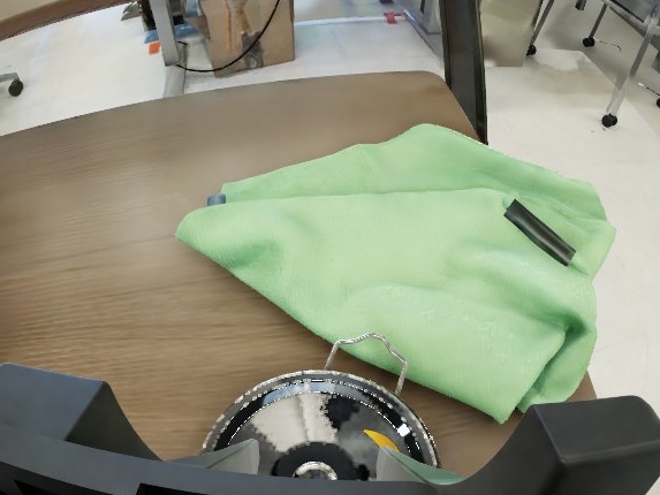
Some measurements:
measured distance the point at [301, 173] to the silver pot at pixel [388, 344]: 13.9 centimeters
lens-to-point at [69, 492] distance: 3.3 centimeters
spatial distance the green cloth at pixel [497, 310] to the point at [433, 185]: 9.6 centimeters
